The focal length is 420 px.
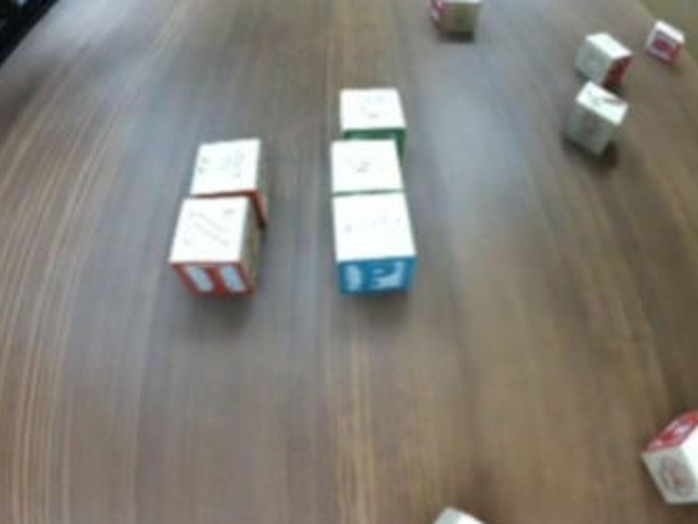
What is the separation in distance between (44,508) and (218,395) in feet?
0.347

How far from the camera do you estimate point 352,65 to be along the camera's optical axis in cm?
25.8

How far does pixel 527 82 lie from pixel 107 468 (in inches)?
13.02

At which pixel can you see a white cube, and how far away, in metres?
(692, 449), 0.108 metres

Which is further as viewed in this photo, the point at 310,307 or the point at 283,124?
the point at 283,124

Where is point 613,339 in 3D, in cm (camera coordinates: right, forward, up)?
(12.1, 16.3, -3.8)

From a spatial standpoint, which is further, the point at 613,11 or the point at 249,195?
the point at 613,11

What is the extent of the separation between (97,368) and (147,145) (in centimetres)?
13.3

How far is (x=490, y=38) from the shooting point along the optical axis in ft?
0.922

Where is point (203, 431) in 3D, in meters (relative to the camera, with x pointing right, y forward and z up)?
(-0.059, 0.151, -0.067)

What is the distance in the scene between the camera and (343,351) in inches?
6.56

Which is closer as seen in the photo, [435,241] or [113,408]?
[113,408]

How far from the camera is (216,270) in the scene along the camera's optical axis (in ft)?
0.521

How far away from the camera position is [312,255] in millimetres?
188

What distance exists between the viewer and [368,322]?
17.3 cm

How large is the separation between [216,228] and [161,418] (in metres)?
0.081

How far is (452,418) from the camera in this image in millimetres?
152

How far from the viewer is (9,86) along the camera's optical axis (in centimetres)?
27.4
